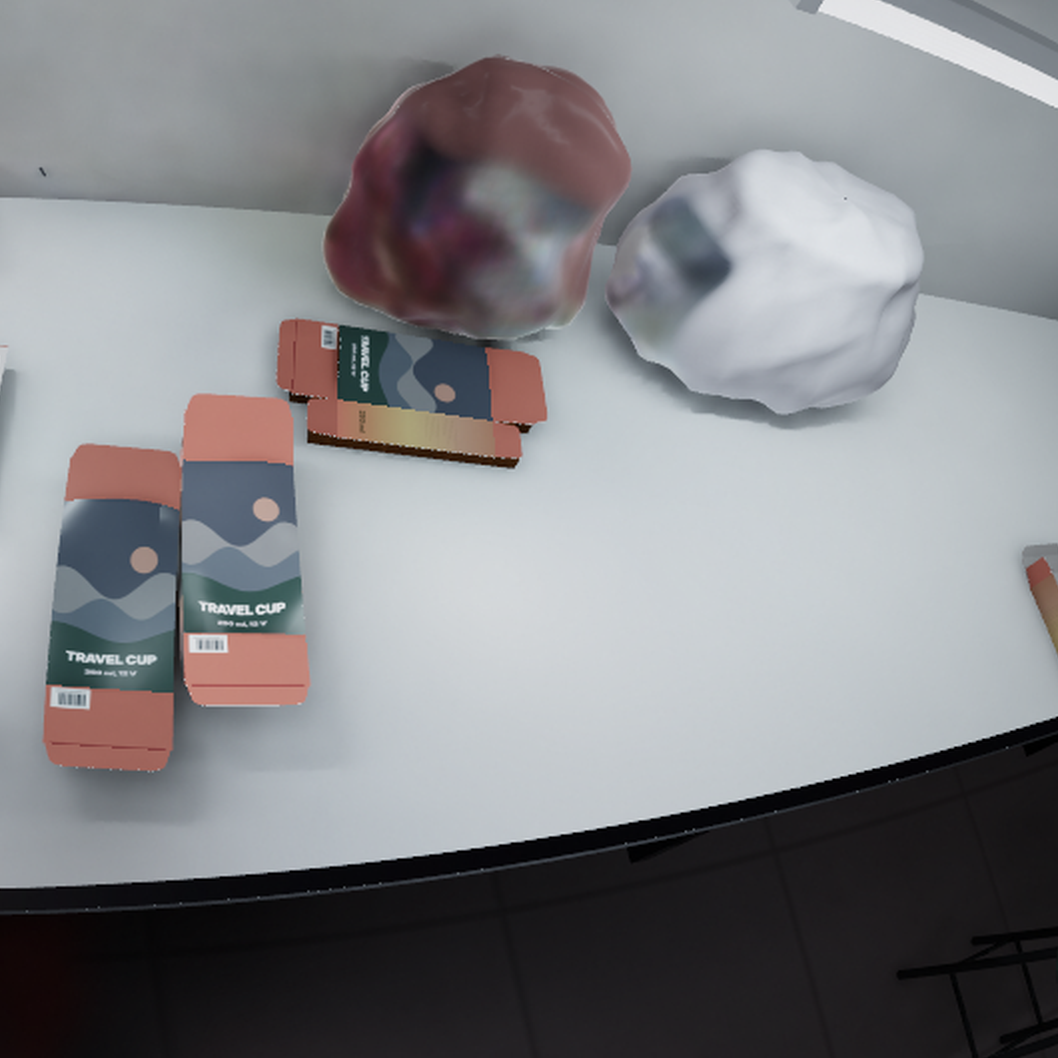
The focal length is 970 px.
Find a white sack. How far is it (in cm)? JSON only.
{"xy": [757, 234], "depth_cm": 116.4}
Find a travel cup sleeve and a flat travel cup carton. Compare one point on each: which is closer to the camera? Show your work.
Travel cup sleeve: pixel (224, 649), depth ≈ 85.5 cm
Flat travel cup carton: pixel (378, 402), depth ≈ 111.9 cm
Comparison: 85.5 < 111.9
Answer: travel cup sleeve
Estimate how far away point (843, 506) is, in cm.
133.3
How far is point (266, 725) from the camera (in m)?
0.883
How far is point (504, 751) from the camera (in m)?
0.953
